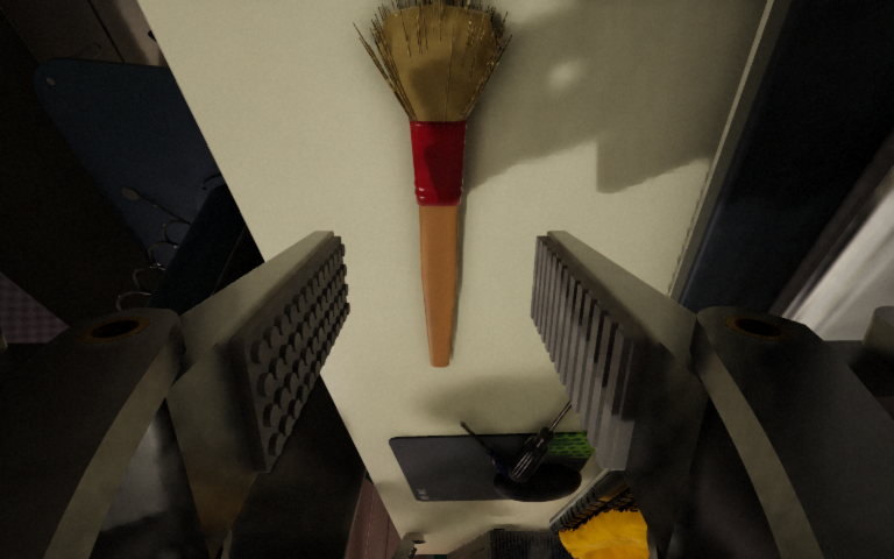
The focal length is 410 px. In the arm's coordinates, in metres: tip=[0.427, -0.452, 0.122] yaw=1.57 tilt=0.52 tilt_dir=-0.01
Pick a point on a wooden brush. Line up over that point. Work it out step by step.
Wooden brush: at (434, 43)
Going straight down, the gripper lands at: (441, 153)
Gap right in the image ≈ -0.001 m
Gap up in the image ≈ 0.036 m
Image right, in the arm's axes = (cos(yaw), sin(yaw)) = (cos(1.57), sin(1.57)) = (0.001, 1.000)
Image up, in the arm's axes = (-sin(yaw), cos(yaw)) = (-1.000, 0.001)
Move = gap right × image right + gap up × image up = -0.001 × (0.001, 1.000) + 0.036 × (-1.000, 0.001) = (-0.036, -0.001) m
Target = tip + move = (0.427, -0.452) + (-0.036, -0.001) = (0.391, -0.453) m
Distance to move = √((-0.036)² + (-0.001)²) = 0.036 m
Lined up to begin with (within 0.02 m)? 0.036 ≥ 0.02, so no
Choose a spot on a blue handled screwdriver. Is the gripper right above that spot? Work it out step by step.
Blue handled screwdriver: at (501, 461)
Going straight down, the gripper lands at: (441, 153)
Gap right in the image ≈ 0.055 m
Gap up in the image ≈ -0.334 m
Image right, in the arm's axes = (cos(yaw), sin(yaw)) = (cos(1.57), sin(1.57)) = (0.001, 1.000)
Image up, in the arm's axes = (-sin(yaw), cos(yaw)) = (-1.000, 0.001)
Move = gap right × image right + gap up × image up = 0.055 × (0.001, 1.000) + (-0.334) × (-1.000, 0.001) = (0.334, 0.055) m
Target = tip + move = (0.427, -0.452) + (0.334, 0.055) = (0.761, -0.397) m
Distance to move = √(0.334² + 0.055²) = 0.338 m
Lined up (within 0.02 m)? 0.338 ≥ 0.02, so no
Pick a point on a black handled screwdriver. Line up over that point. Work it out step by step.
Black handled screwdriver: at (536, 450)
Going straight down, the gripper lands at: (441, 153)
Gap right in the image ≈ 0.079 m
Gap up in the image ≈ -0.284 m
Image right, in the arm's axes = (cos(yaw), sin(yaw)) = (cos(1.57), sin(1.57)) = (0.001, 1.000)
Image up, in the arm's axes = (-sin(yaw), cos(yaw)) = (-1.000, 0.001)
Move = gap right × image right + gap up × image up = 0.079 × (0.001, 1.000) + (-0.284) × (-1.000, 0.001) = (0.284, 0.079) m
Target = tip + move = (0.427, -0.452) + (0.284, 0.079) = (0.711, -0.373) m
Distance to move = √(0.284² + 0.079²) = 0.295 m
Lined up to begin with (within 0.02 m)? 0.295 ≥ 0.02, so no
